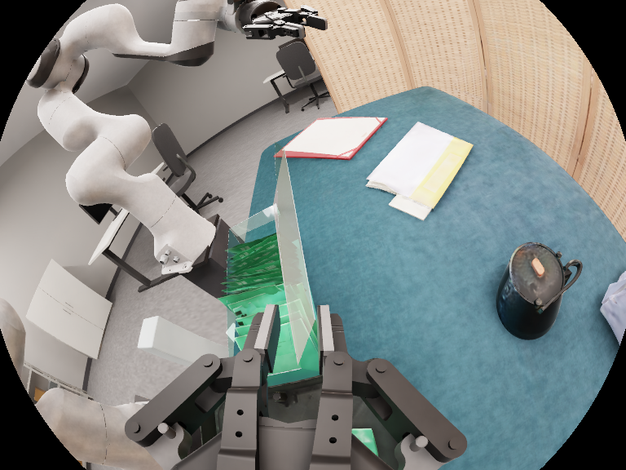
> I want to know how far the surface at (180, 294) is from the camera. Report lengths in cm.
168.0
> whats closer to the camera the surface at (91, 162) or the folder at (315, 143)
surface at (91, 162)
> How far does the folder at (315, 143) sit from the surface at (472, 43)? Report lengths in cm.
87.7
